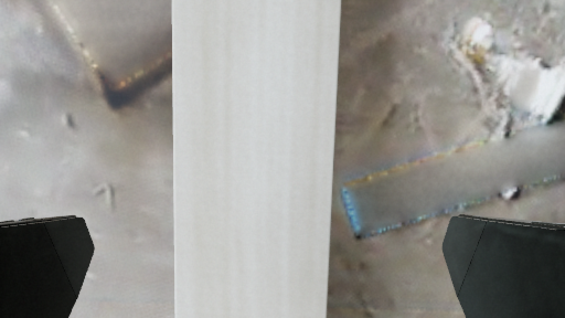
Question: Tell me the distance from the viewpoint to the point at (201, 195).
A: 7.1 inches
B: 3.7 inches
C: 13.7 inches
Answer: A

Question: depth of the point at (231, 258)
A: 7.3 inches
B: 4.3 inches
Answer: A

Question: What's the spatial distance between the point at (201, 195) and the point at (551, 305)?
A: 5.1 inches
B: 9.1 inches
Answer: A

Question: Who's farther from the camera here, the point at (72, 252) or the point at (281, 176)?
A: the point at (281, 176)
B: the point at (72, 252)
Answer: A

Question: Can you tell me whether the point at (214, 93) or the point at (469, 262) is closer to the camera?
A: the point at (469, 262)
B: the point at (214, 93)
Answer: A

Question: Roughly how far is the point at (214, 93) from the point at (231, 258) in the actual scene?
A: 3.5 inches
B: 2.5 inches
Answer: B

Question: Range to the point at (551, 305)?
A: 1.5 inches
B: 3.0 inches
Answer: B

